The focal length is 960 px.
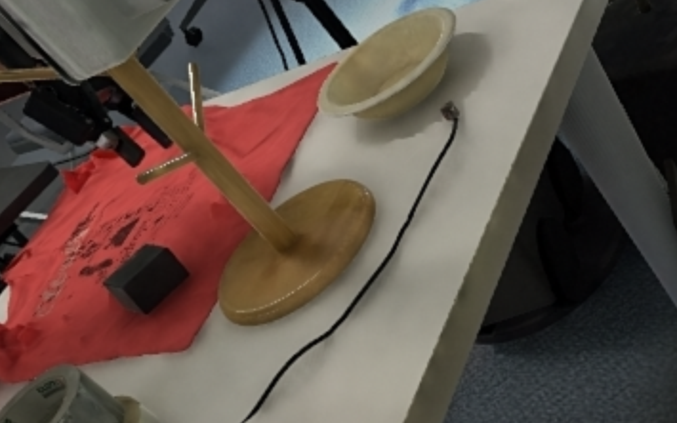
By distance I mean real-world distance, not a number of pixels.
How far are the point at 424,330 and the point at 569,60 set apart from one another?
0.32 meters

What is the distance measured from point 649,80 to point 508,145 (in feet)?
2.15

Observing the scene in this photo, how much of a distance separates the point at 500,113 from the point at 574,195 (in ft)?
3.57

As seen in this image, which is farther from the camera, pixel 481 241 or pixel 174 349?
pixel 174 349

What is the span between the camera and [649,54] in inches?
53.68

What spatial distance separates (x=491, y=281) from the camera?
69.8cm

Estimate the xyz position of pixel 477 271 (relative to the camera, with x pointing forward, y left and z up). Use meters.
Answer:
(0.688, -0.100, -0.043)

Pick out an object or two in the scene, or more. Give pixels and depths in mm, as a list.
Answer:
- cream bowl (420,50): 999 mm
- thin black cable (449,107): 864 mm
- grey tape roll (84,416): 742 mm
- wooden mug tree (292,237): 845 mm
- black power adapter (140,292): 917 mm

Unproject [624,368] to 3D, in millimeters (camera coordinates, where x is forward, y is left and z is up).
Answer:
(1527, -470, -258)

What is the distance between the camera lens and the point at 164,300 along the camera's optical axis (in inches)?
36.78

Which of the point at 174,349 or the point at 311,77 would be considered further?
the point at 311,77

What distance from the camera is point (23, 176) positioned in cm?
141.4

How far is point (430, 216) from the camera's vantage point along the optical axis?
768 millimetres

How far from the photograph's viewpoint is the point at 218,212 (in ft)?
3.26

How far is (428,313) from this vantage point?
0.67 meters

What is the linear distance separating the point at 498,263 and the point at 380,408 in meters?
0.15

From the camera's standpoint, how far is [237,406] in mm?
737
